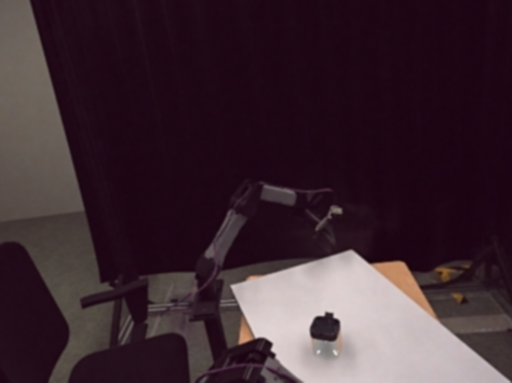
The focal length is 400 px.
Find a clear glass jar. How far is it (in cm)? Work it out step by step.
Location: (322, 329)
Endpoints: (311, 338), (341, 335)
Apparent size = sqrt((341 - 311)^2 + (338 - 335)^2) = 30 px
Real size: about 8.2 cm
Depth = focal length * real size / apparent size = 400 * 8.2 / 30 = 109.3 cm
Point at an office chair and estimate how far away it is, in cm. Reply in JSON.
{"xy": [9, 332], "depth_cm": 120.9}
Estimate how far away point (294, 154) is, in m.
2.714
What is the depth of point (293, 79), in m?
2.560
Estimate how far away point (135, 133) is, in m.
2.773
